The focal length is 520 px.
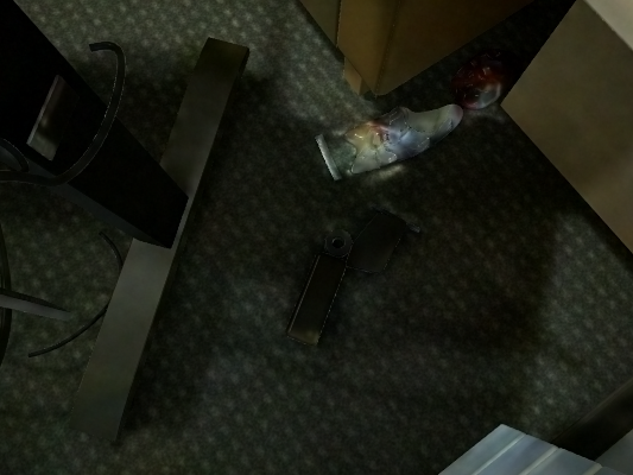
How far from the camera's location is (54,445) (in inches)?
30.53

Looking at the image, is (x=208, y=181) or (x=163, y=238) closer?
(x=163, y=238)

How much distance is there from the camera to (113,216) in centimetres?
57.3

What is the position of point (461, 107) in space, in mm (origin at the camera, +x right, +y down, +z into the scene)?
(251, -225, 883)

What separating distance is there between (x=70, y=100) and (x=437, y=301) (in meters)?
0.604

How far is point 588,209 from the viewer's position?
0.843 m

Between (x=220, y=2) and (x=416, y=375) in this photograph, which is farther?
(x=220, y=2)

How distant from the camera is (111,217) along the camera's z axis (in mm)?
588

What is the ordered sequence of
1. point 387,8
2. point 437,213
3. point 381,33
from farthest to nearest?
1. point 437,213
2. point 381,33
3. point 387,8

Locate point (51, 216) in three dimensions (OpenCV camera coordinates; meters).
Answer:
(-0.427, -0.034, 0.848)

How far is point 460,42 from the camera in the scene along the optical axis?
2.519ft

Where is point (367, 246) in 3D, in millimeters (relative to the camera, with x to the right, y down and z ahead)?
(81, 14, 814)

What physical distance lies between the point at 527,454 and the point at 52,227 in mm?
755

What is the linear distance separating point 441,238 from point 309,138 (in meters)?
0.276

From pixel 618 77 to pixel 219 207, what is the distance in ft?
1.924

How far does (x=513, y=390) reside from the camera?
2.575 feet

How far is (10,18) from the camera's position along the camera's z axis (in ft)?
1.090

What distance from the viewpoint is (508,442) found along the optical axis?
0.553 metres

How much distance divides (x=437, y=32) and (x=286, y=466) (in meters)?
0.652

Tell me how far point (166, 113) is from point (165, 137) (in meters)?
0.043

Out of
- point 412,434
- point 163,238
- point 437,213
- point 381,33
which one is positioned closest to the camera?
point 381,33

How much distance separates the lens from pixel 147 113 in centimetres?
88.4
